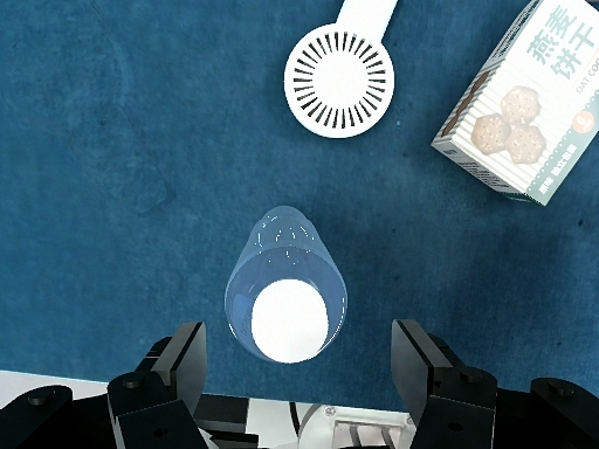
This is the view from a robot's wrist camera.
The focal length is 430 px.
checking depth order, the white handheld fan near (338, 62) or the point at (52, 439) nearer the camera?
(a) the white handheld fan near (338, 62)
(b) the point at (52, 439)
b
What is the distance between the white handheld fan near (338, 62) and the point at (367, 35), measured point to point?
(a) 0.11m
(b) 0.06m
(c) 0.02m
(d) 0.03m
d
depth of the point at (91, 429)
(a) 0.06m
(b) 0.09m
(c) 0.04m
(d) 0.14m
b
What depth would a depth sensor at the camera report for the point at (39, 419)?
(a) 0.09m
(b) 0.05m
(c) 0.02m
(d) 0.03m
a
